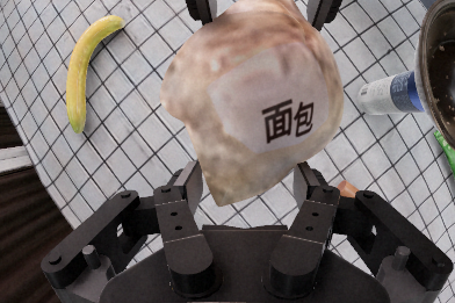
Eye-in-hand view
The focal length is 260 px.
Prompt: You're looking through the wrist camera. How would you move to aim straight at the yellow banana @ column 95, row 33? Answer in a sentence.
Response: To center the yellow banana on the tool axis, the gripper moves 22.9 centimetres to the left and 13.9 centimetres up.

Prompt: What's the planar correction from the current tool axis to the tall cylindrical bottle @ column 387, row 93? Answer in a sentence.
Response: The end effector points straight at the tall cylindrical bottle @ column 387, row 93 after shifting 15.4 centimetres to the right and 4.5 centimetres up.

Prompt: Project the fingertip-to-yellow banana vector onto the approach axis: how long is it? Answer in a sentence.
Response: Looking down the gripper's axis, the fingertips are behind the yellow banana by 20.5 centimetres.

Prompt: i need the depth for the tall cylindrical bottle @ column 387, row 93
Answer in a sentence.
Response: From the lens, the tall cylindrical bottle @ column 387, row 93 is about 25.7 centimetres away.

